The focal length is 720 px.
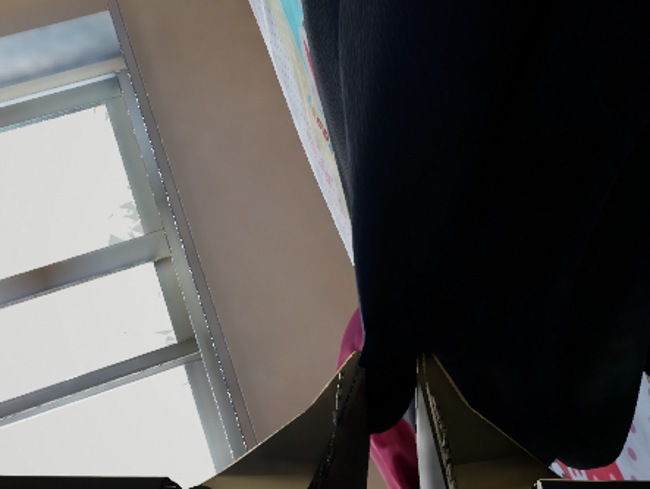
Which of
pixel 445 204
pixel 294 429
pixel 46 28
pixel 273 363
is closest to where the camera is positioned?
pixel 294 429

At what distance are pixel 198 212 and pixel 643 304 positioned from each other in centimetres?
140.9

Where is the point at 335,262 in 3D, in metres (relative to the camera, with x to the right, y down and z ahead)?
(0.022, 0.037, 1.495)

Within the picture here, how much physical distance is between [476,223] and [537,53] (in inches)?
1.50

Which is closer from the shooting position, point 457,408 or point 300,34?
point 457,408

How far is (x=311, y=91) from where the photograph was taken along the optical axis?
92.7cm

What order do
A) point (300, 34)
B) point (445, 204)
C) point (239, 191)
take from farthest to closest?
point (239, 191) → point (300, 34) → point (445, 204)

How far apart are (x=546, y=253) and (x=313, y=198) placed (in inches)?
55.51

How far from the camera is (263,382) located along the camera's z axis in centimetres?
141.6

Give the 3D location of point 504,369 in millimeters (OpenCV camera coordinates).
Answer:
(42, 30, 168)

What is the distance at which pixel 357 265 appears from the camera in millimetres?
136

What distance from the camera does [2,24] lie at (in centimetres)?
162.9

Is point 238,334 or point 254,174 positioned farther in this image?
point 254,174

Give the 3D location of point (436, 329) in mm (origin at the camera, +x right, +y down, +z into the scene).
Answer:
(23, 17, 145)

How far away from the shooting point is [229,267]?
1.483 metres

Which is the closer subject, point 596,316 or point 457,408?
point 457,408

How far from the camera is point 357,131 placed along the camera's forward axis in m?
0.134

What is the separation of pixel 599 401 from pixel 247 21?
159.6cm

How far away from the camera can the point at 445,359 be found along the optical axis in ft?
0.517

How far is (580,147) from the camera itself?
106mm

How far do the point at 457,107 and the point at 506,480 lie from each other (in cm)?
5.4

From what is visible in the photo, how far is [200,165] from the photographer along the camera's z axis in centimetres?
154.8

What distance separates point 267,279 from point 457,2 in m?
1.397
